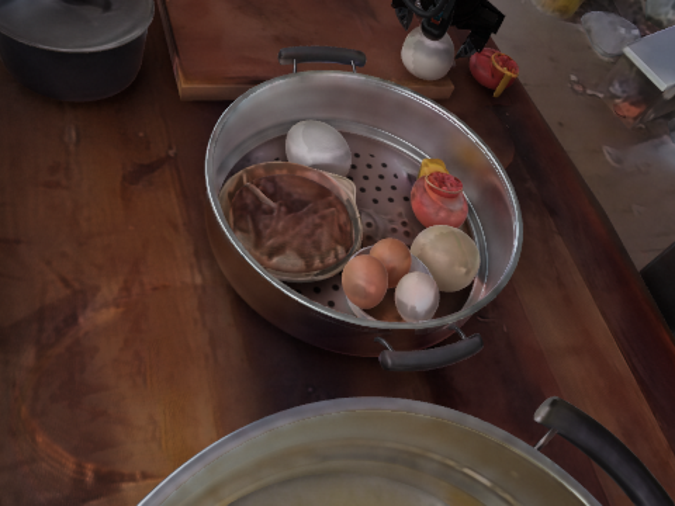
> So how far away from us is the white steamed bun at (426, 54) in this picture? Use cm. Reply in plain English.
That's 86.8 centimetres.
> how far between the brown wrinkled food at (293, 211) and the brown egg at (366, 271)
Use cm. Reply in plain English.
The distance is about 13.0 centimetres.
> Depth estimate for the brown wrinkled food at (293, 211), please. Use cm. Reply in plain English.
Its depth is about 69.2 centimetres.
